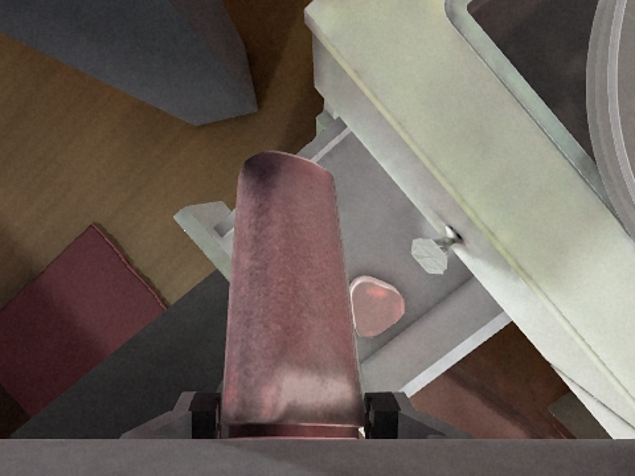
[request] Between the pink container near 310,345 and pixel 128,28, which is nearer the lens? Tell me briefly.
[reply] The closer one is the pink container near 310,345.
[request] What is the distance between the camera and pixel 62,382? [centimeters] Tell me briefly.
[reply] Roughly 98.7 cm from the viewpoint.
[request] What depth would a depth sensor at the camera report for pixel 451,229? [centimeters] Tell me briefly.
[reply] Roughly 27.8 cm.
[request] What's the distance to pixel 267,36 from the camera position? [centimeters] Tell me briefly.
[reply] About 91.2 cm from the camera.
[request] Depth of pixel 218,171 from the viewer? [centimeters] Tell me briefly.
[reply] I'd estimate 94.5 cm.
